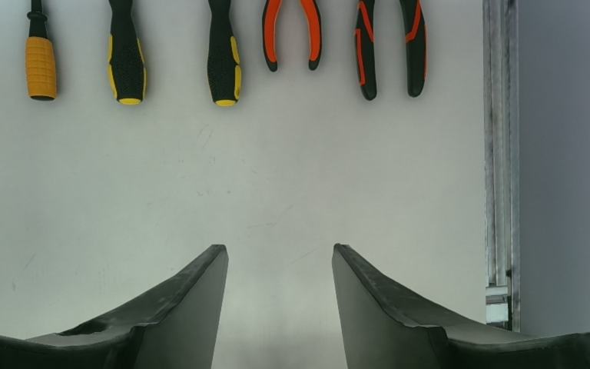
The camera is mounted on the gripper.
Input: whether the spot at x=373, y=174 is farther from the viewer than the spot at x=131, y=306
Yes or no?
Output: yes
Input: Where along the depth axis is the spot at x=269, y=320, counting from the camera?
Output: 14.2 inches
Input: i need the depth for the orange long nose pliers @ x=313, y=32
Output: 12.7 inches
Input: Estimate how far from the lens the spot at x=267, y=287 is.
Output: 14.1 inches
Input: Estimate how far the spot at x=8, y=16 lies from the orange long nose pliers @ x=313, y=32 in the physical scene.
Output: 11.4 inches
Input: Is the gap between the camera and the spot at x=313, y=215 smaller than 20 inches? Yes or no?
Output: yes
